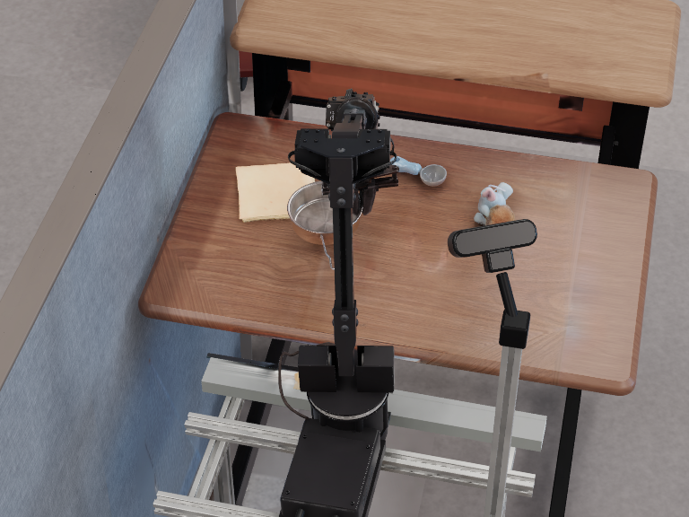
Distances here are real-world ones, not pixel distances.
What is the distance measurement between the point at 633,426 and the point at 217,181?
918 mm

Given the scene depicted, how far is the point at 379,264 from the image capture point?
217.8 cm

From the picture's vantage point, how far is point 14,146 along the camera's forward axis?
3267 mm

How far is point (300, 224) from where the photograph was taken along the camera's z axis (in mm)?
2175

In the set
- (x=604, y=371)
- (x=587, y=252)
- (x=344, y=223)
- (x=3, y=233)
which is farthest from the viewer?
(x=3, y=233)

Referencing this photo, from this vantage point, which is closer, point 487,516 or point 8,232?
point 487,516

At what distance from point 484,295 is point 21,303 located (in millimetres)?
621

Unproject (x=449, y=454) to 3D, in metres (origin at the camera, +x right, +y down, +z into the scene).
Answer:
(0.175, 0.325, 2.748)

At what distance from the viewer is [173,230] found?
87.42 inches

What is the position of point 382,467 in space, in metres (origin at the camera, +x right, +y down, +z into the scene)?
(0.045, 0.245, 1.954)

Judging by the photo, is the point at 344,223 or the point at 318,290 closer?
the point at 344,223

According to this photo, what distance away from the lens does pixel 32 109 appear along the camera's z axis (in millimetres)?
3345

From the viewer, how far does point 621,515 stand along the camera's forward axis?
8.739 ft

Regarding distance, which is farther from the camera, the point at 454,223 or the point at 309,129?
the point at 454,223

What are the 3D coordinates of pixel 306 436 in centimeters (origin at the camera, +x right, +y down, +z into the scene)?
(-4.4, 20.4, 190.0)

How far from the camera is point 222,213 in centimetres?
224.3

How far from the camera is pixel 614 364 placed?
2060 millimetres

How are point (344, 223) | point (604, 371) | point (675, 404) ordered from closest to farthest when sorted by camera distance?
point (344, 223) → point (604, 371) → point (675, 404)

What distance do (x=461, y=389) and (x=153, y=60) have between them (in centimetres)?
98.1

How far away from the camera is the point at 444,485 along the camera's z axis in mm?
2705

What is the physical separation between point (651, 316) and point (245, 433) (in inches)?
47.14

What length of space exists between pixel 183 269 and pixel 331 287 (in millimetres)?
196

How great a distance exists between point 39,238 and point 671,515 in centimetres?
124.6
